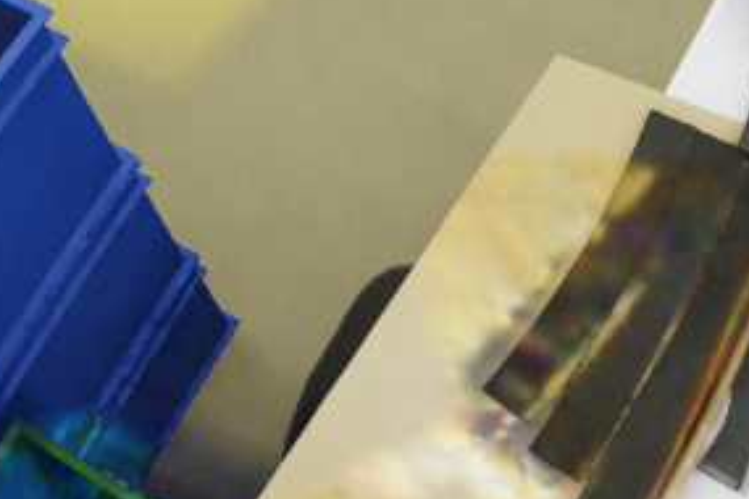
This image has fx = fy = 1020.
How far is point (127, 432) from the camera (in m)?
1.609
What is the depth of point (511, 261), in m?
0.991
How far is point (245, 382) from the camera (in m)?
1.841
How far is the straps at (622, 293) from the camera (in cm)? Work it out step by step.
True size: about 11.0 cm
Edge pixels: (573, 264), (670, 322)
Size in the image = sqrt((670 - 573)^2 + (322 - 264)^2) = 113 px
Distance from the camera = focal length * true size / size in the image = 1020 * 11.0 / 113 = 99.3 cm
